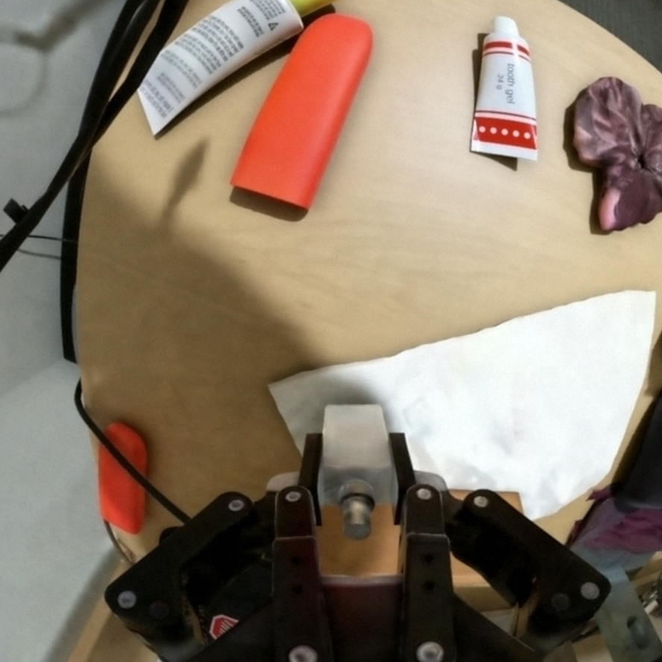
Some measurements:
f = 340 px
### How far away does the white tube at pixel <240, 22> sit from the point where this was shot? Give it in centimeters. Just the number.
11.0

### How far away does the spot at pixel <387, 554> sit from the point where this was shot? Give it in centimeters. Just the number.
16.4

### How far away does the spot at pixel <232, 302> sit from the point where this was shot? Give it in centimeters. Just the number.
18.0

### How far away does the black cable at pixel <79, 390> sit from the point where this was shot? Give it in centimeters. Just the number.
21.6

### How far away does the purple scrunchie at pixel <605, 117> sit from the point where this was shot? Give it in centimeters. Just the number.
11.7

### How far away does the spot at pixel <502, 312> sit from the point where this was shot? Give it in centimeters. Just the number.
17.2

